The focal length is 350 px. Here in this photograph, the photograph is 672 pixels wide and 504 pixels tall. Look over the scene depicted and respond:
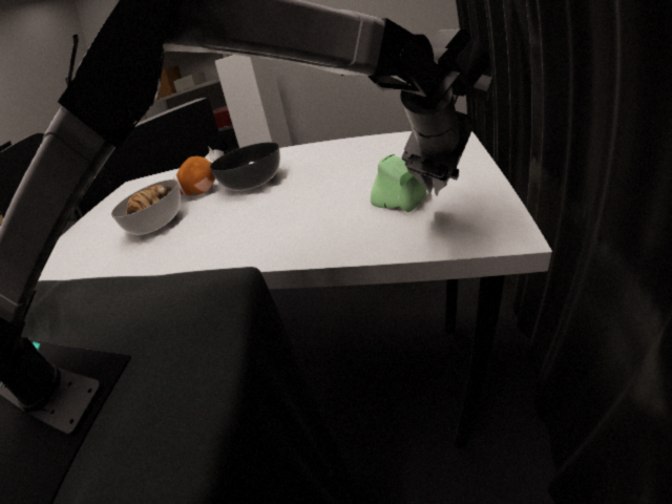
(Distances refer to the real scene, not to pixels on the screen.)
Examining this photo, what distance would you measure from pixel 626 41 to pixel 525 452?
3.368 feet

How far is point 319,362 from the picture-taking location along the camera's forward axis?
1.252 m

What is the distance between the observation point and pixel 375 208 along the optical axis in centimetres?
58.3

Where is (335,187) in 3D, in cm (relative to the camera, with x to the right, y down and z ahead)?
(-0.1, -12.8, 68.5)

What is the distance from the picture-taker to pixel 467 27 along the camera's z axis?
1.497 meters

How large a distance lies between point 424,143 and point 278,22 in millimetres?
235

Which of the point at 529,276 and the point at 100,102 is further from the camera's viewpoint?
the point at 529,276

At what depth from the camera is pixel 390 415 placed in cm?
101.9

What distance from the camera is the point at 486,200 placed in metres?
0.542

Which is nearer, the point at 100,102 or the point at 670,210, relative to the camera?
the point at 100,102

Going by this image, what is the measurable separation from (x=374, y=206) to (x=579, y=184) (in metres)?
0.511

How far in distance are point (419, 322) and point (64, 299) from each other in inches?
46.66

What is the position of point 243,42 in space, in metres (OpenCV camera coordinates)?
(-0.071, -0.161, 0.228)

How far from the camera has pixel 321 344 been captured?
1.324 metres

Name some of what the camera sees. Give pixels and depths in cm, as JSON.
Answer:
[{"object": "grey bowl", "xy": [152, 212], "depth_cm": 64.0}, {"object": "round orange-brown toy", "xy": [191, 176], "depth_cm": 76.5}, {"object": "black bowl", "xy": [230, 164], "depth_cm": 82.8}]

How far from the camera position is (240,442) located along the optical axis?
0.248m

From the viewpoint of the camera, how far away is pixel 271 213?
64.2 centimetres

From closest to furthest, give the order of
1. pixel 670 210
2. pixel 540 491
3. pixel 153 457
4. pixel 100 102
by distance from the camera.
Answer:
pixel 100 102, pixel 153 457, pixel 670 210, pixel 540 491
